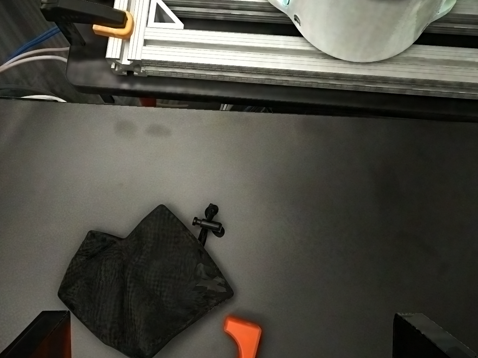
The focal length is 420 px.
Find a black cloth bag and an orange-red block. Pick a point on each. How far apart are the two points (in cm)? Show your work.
Black cloth bag: pixel (144, 287), depth ≈ 36.0 cm
Orange-red block: pixel (247, 333), depth ≈ 34.3 cm
Offset in the image plane ≈ 9.2 cm
Depth offset = 36.0 - 34.3 = 1.7 cm
Distance = sqrt(offset in the image plane^2 + depth offset^2) = sqrt(9.2^2 + 1.7^2) = 9.4 cm
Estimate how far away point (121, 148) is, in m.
0.413
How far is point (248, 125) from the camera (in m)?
0.414
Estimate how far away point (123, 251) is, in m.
0.376
